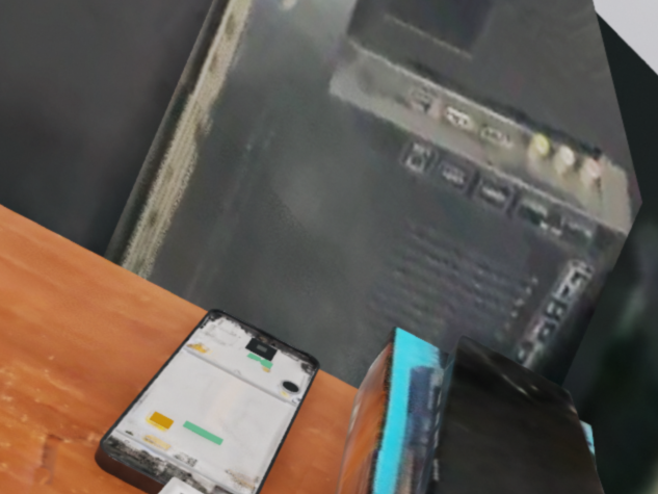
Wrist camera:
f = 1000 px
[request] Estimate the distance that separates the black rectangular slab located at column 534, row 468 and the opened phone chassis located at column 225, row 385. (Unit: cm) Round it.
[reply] 15 cm
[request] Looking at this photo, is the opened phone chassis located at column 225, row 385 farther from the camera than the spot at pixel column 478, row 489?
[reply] yes
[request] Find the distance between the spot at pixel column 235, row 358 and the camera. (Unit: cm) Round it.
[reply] 49 cm
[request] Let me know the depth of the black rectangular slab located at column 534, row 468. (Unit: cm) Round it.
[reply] 40 cm
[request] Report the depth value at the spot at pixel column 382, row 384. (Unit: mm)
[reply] 452 mm
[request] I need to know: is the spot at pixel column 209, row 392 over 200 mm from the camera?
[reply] yes
